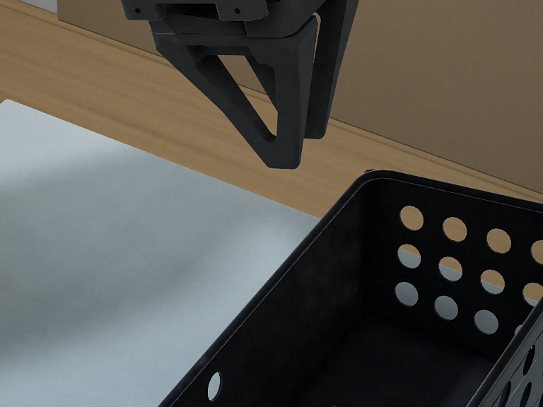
Estimate how far from the lens point (51, 34) is. (in metres) -> 2.61
What is the direct line distance between point (51, 34) and point (41, 16) in metres? -> 0.05
Would you say point (471, 238) or point (542, 58) is farther from the camera? -> point (542, 58)
Given 3.9 meters, is point (458, 51) nearer the camera than that? -> yes
What's the camera's distance to point (41, 16) in metres? -> 2.65
Find the distance between point (82, 63) and point (471, 238). (in metres) -> 1.67
Point (339, 268) — depth in metres? -> 0.94
